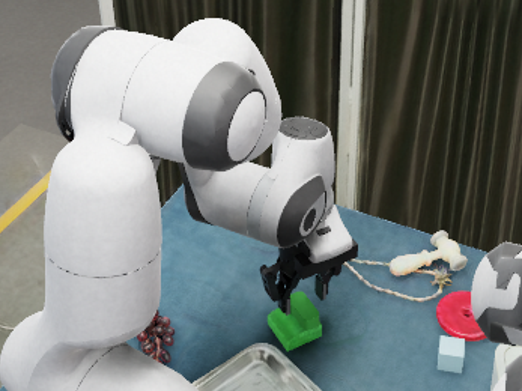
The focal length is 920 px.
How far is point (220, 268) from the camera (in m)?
1.584
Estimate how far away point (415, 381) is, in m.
1.377
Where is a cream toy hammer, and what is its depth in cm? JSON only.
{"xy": [402, 262], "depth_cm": 153.8}
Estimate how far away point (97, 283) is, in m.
0.832
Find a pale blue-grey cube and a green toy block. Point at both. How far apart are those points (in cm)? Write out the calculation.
Pale blue-grey cube: pixel (449, 345), depth ≈ 138.4 cm
Green toy block: pixel (292, 330), depth ≈ 143.4 cm
Offset in the image plane ≈ 23.2 cm
Depth offset = 143.4 - 138.4 = 5.0 cm
Distance = √(offset in the image plane² + depth offset²) = √(23.2² + 5.0²) = 23.7 cm
